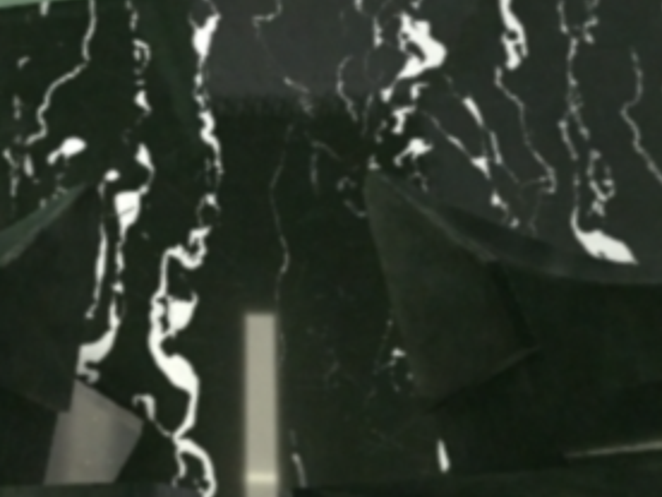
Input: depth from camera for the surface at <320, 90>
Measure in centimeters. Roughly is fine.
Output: 27cm
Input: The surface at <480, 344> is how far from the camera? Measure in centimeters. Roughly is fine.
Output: 10cm
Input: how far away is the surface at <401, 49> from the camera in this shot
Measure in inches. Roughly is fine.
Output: 11in
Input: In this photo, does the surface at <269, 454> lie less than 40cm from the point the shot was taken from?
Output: yes
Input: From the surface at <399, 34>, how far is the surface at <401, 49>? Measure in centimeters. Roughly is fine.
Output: 1cm
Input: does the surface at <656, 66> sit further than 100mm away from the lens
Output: yes
